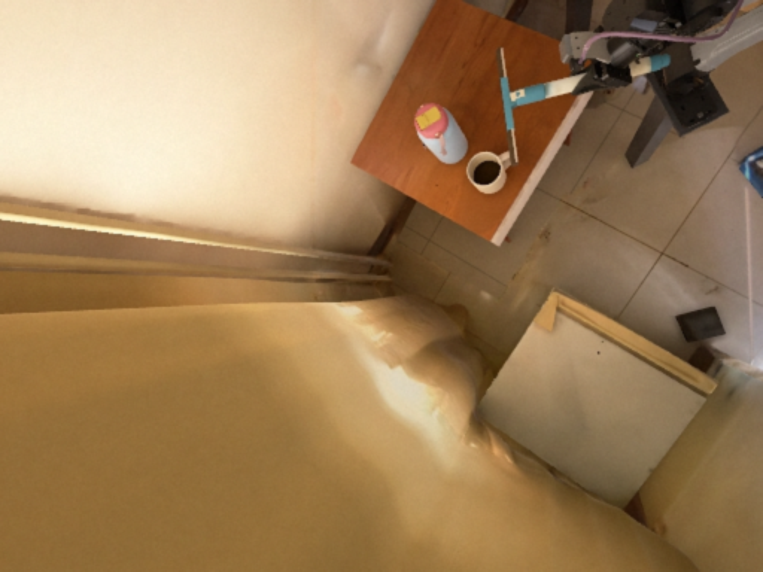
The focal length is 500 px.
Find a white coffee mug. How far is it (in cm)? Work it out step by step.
Position in the image: (482, 170)
Edges: (487, 152), (490, 193)
Apparent size = √((490 - 487)² + (193 - 152)²) = 41 px
Physical size ≈ 9.7 cm
Distance = focal length · physical size / apparent size = 500 · 9.7 / 41 = 118.3 cm
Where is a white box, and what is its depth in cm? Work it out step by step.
Position in the image: (593, 386)
Edges: (551, 466), (637, 333)
Apparent size = √((637 - 551)² + (466 - 333)²) = 158 px
Physical size ≈ 43.3 cm
Distance = focal length · physical size / apparent size = 500 · 43.3 / 158 = 137.0 cm
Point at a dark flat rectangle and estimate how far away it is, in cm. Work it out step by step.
Position in the image: (699, 323)
Edges: (696, 310), (704, 339)
Apparent size = √((704 - 696)² + (339 - 310)²) = 30 px
Physical size ≈ 10.0 cm
Distance = focal length · physical size / apparent size = 500 · 10.0 / 30 = 166.7 cm
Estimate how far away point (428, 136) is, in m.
1.07
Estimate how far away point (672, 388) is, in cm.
129.2
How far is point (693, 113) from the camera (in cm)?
107.7
